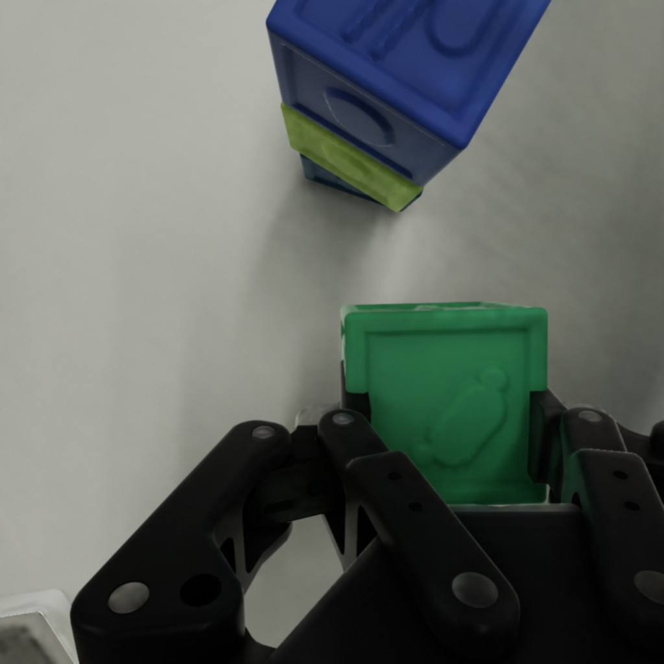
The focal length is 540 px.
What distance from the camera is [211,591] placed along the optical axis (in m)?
0.08

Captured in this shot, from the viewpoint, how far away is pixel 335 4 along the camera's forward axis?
121 mm

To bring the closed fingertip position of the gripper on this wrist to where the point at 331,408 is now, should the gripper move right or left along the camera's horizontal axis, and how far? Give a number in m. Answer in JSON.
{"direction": "left", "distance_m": 0.031}

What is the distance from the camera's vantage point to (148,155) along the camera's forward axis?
273mm

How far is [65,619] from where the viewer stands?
28.7cm

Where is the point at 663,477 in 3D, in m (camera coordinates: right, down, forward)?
(0.072, 0.032, 0.118)

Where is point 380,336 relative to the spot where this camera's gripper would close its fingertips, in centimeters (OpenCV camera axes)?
(-1.8, -1.5, -3.0)

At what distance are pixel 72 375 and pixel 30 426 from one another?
0.04 meters

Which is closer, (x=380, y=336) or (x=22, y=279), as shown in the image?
(x=380, y=336)

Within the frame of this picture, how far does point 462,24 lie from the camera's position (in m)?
0.12

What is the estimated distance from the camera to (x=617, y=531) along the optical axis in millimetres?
83

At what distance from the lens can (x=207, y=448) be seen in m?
0.29

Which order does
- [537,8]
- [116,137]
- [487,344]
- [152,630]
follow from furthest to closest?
[116,137] → [487,344] → [537,8] → [152,630]

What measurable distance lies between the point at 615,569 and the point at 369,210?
0.23 m

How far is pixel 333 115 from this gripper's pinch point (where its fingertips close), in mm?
86

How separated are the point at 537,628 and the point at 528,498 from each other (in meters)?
0.08

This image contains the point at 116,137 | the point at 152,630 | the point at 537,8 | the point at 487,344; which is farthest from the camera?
the point at 116,137

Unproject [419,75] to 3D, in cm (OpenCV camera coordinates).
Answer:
(2.0, -5.9, 12.3)

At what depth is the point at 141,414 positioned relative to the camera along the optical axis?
0.29 meters

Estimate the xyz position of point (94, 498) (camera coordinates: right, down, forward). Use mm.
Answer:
(-128, 90, 290)

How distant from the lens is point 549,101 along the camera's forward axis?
10.78 inches

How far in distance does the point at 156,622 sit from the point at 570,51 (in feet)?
1.00

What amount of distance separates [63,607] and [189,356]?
0.15 metres

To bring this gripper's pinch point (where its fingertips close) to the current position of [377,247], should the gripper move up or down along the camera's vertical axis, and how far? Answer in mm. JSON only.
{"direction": "up", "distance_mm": 60}

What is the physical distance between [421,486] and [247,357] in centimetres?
20.1

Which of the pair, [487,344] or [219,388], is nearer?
[487,344]

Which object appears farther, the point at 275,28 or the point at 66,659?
the point at 66,659
